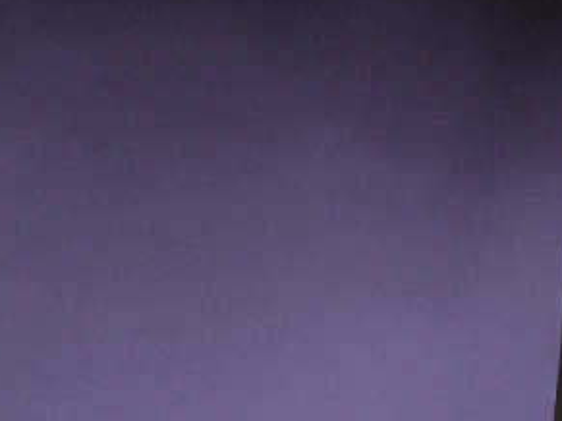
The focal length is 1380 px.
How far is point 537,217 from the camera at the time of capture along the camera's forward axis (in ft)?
0.48

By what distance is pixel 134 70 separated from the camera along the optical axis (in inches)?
5.49

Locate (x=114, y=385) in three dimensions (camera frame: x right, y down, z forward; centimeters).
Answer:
(-1.8, 1.9, 15.2)

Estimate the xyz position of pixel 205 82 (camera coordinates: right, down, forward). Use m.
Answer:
(-0.008, -0.013, 0.140)

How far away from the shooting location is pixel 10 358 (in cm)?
15.1

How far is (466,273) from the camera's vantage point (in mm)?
148

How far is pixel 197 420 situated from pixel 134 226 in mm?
24

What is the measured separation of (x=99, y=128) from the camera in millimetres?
141

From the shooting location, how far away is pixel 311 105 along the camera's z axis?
0.14m

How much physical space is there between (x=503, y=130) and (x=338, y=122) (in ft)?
0.06

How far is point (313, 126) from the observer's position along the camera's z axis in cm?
14.2

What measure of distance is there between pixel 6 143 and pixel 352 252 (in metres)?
0.04

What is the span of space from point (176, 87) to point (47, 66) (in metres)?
0.01

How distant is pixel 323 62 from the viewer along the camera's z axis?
140mm

